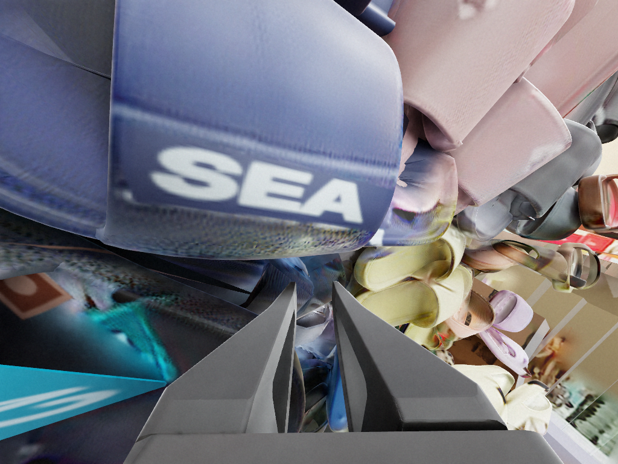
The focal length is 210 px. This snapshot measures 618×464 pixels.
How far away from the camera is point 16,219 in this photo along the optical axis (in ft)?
0.263

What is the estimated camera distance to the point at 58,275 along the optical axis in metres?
0.075

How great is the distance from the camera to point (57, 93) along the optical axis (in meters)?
0.065

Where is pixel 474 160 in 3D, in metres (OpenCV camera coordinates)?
(0.144, -0.062, 0.182)

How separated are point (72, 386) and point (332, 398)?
412 mm

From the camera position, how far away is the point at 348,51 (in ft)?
0.234

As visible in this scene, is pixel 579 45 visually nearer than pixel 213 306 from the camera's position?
No

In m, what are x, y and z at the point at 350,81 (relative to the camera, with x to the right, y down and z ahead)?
(0.014, -0.051, 0.071)

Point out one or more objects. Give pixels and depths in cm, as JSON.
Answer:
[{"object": "lilac slippers", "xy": [521, 315], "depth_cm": 50.5}]

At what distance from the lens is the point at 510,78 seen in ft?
0.426

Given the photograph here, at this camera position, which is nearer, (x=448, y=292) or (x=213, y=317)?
(x=213, y=317)

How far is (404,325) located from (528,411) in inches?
9.97

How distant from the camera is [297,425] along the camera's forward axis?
10.1 centimetres

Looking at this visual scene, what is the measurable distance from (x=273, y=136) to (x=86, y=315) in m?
0.099

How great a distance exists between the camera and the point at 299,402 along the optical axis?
0.325 feet

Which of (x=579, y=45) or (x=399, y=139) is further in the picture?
(x=579, y=45)

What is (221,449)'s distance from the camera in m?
0.034

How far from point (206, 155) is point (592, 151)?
1.444 ft
